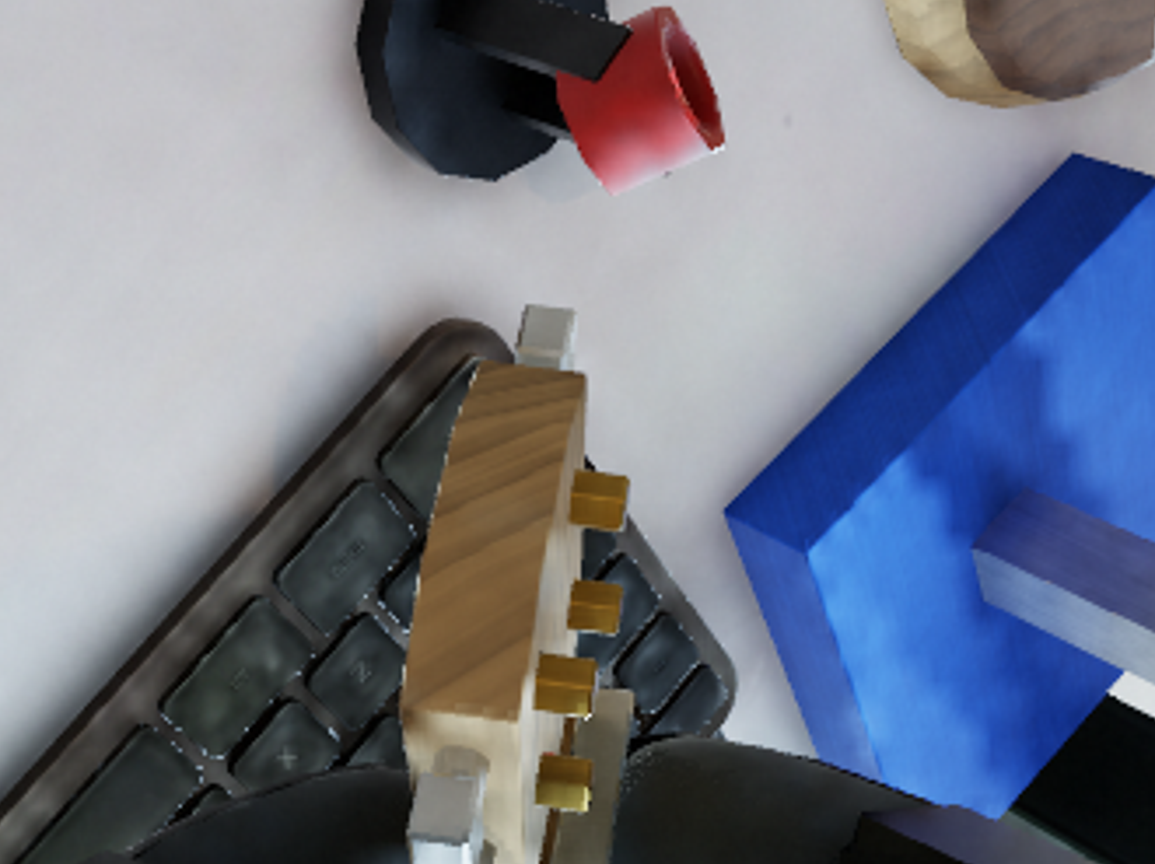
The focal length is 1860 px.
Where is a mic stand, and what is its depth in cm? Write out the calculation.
Position in the image: (456, 61)
Opposite edges: (361, 71), (706, 71)
Span in pixels = 706 - 361 = 345 px
Real span ~ 5.1 cm
Depth = focal length * real span / span in pixels = 1860 * 5.1 / 345 = 27.5 cm
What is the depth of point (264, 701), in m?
0.304
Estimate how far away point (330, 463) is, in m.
0.297
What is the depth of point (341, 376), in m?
0.300
